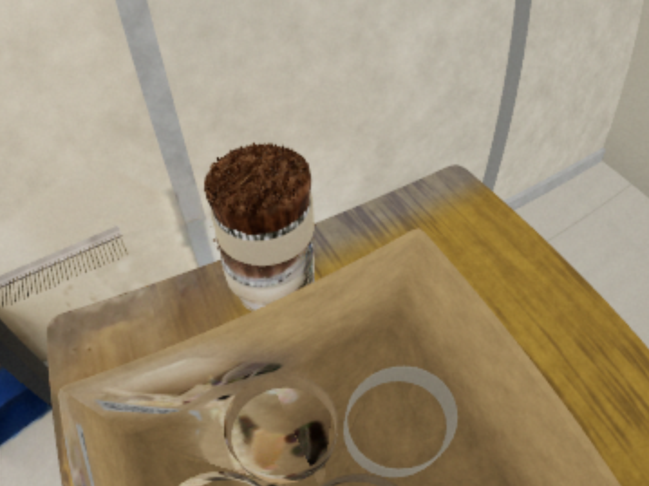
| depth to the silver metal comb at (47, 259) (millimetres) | 230 |
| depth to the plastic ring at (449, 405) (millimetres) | 322 |
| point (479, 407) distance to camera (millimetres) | 302 |
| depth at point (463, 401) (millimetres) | 324 |
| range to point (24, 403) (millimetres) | 1091 |
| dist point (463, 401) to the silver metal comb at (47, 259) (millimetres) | 321 |
